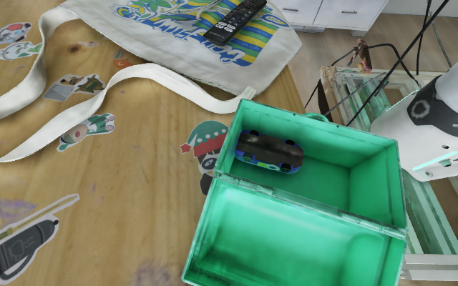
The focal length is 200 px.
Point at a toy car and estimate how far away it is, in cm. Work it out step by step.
Pixel: (265, 146)
Edges: (237, 142), (302, 160)
Size in pixels = sqrt((302 - 237)**2 + (160 - 142)**2) = 67 px
True size ~ 6.7 cm
Depth = focal length * true size / size in pixels = 200 * 6.7 / 67 = 20.0 cm
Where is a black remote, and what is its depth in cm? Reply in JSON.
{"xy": [241, 14], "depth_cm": 32.4}
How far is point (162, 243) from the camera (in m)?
0.176
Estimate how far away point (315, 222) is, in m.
0.168
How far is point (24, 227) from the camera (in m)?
0.177
